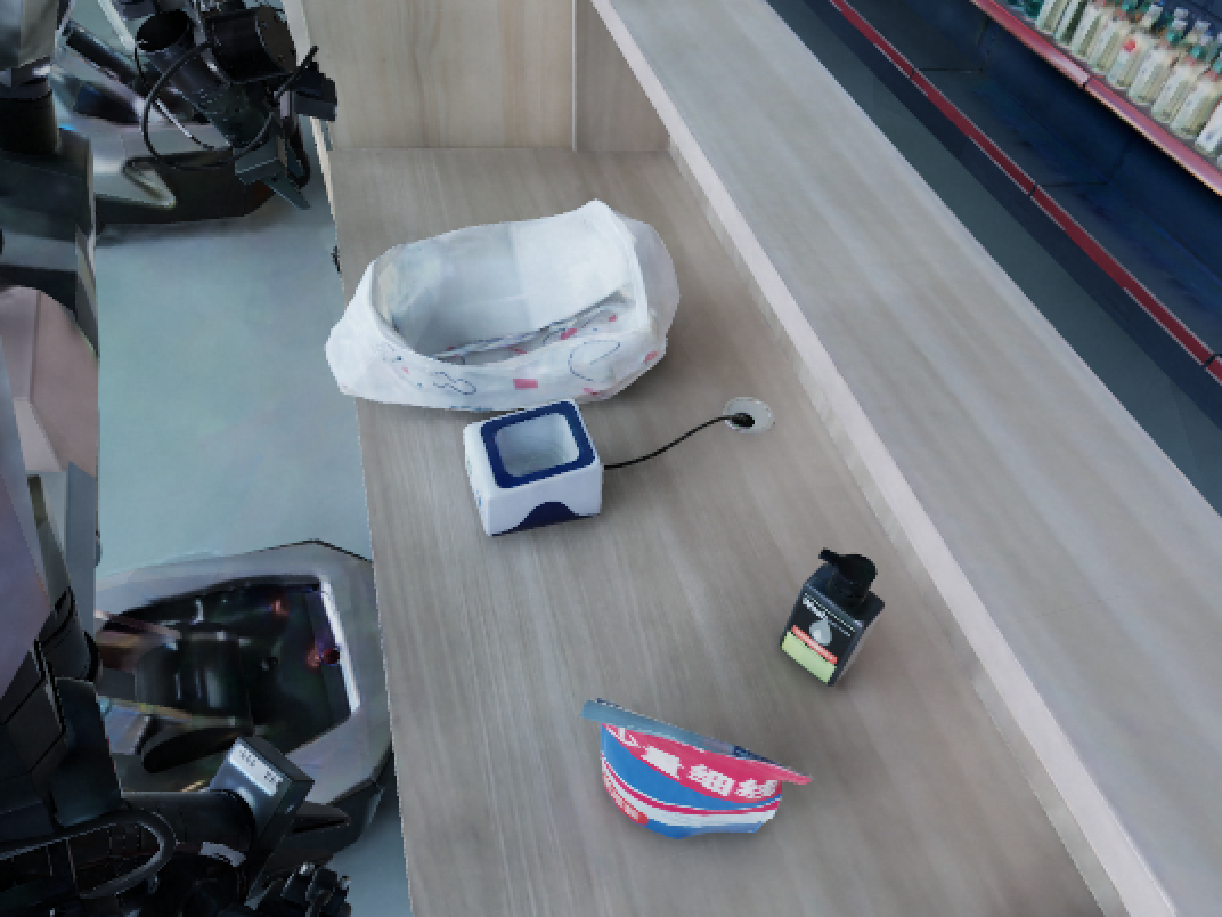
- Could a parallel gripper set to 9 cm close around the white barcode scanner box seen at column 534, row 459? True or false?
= False
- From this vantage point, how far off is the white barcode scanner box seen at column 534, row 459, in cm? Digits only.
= 70
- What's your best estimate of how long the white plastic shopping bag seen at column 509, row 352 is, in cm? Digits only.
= 36
